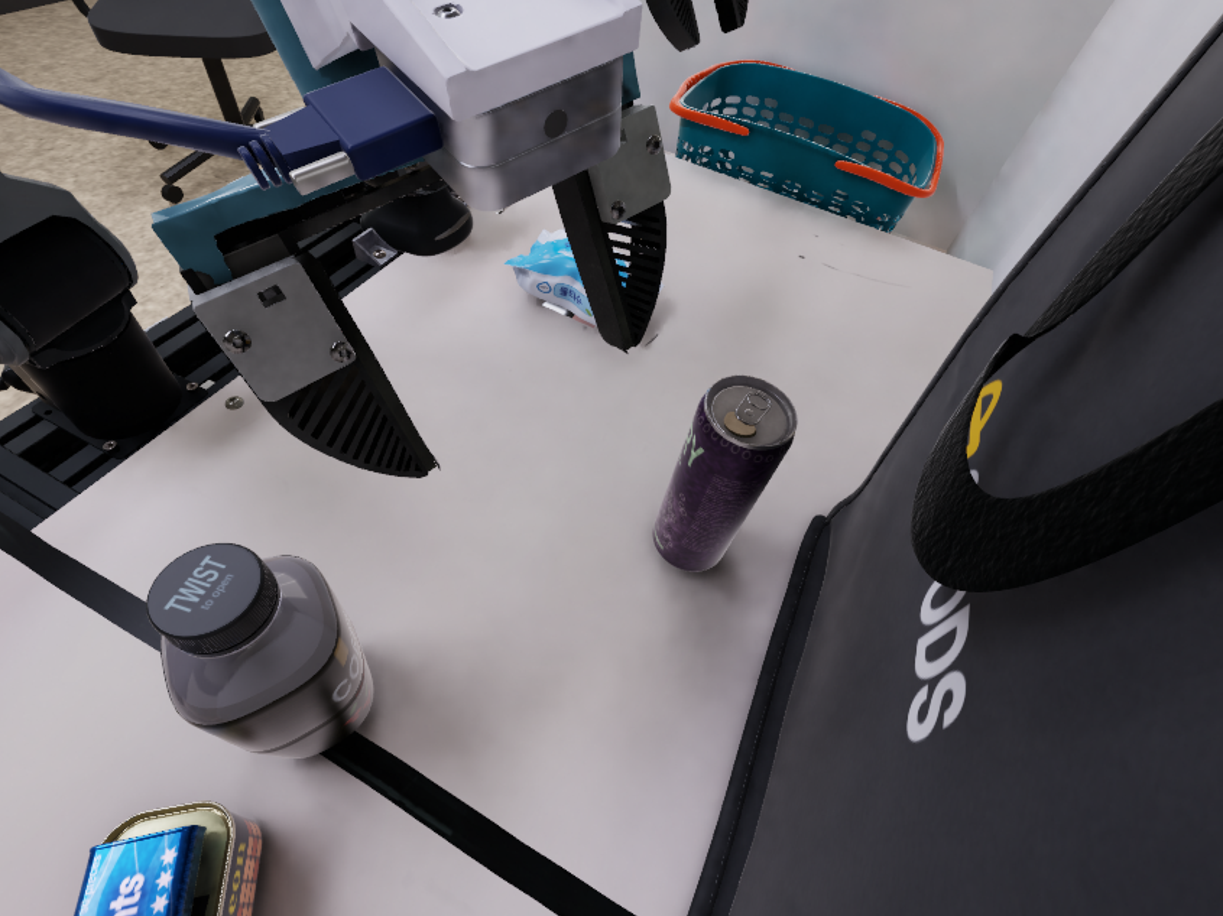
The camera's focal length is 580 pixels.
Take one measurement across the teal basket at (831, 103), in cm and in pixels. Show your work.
Real span ≈ 38.0 cm
Edges: (678, 91), (936, 183)
Span in pixels = √((936 − 678)² + (183 − 91)²) = 274 px
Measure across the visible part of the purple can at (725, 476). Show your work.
Real span ≈ 5.5 cm
Edges: (681, 449), (758, 497)
Span in pixels = √((758 − 681)² + (497 − 449)²) = 91 px
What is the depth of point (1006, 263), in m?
0.700
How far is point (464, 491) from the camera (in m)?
0.444
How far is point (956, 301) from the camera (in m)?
0.685
